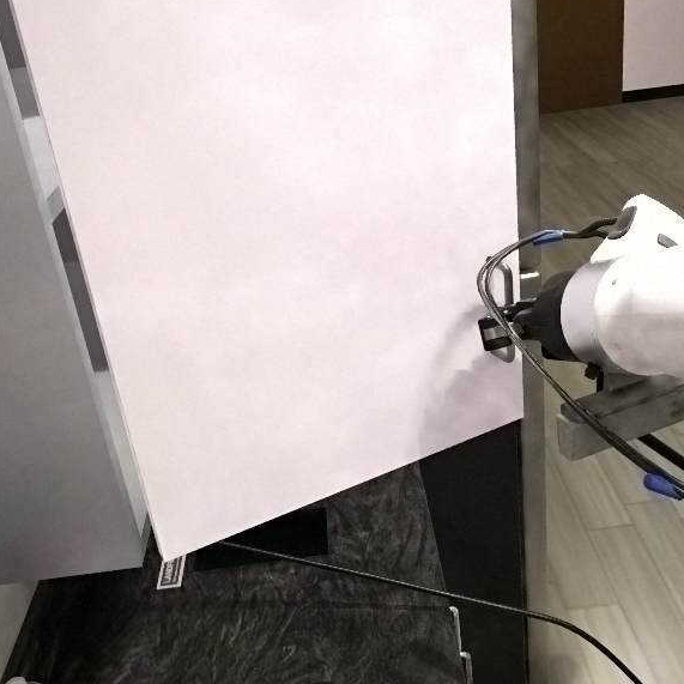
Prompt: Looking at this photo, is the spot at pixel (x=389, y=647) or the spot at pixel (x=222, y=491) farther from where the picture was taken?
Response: The spot at pixel (x=389, y=647).

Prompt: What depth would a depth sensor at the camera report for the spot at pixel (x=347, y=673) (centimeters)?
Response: About 123 cm.

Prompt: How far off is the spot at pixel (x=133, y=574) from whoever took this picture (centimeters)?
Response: About 148 cm.

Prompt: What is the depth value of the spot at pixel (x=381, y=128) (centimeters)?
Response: About 72 cm.

